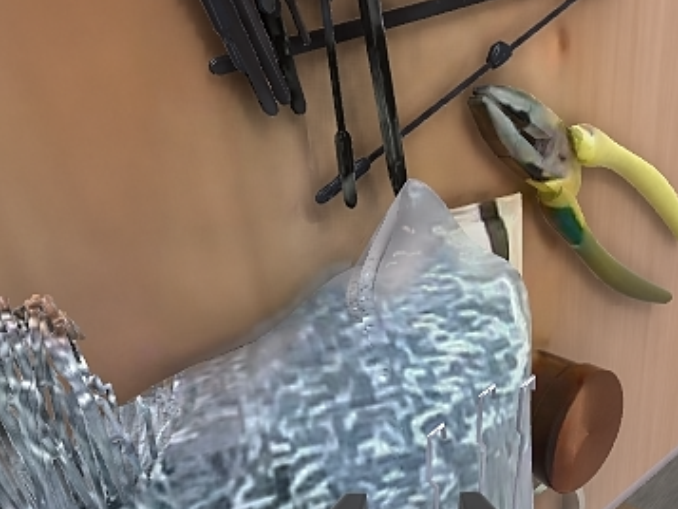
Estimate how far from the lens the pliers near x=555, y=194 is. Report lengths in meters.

0.237 m.

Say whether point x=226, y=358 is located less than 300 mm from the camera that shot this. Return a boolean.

True

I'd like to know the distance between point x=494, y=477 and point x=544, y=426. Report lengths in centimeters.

11.0 cm.

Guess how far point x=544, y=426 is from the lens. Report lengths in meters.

0.224 m.

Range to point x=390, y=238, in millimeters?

166 mm.

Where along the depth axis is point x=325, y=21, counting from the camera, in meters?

0.158 m.

